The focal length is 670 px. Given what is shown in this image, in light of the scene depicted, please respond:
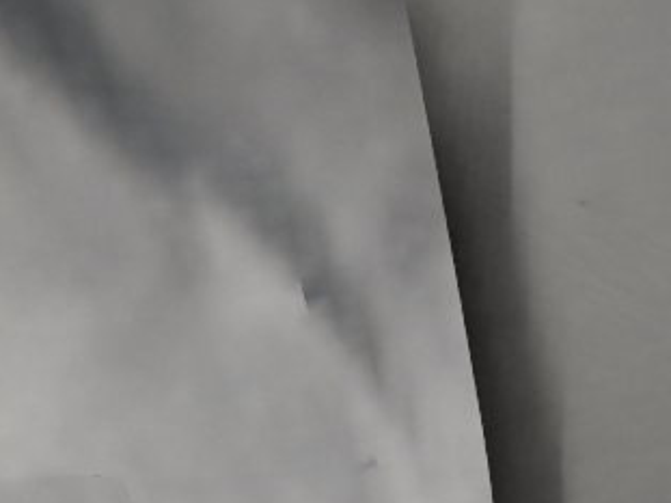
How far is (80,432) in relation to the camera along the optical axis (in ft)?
0.232

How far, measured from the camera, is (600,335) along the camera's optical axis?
0.082 meters

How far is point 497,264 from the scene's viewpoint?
83 millimetres

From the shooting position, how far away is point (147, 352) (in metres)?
0.068

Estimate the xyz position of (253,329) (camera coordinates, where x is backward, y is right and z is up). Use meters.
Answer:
(-0.068, -0.007, -0.008)

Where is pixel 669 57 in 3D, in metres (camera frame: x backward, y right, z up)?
(-0.077, 0.039, 0.022)

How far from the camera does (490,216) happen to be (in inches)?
3.27

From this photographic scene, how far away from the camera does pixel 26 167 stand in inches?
2.40

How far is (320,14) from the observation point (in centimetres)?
6.4

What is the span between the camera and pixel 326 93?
6.6 cm

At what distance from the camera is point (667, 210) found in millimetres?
78

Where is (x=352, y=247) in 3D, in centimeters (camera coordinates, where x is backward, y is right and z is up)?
(-6.8, 0.2, 0.0)
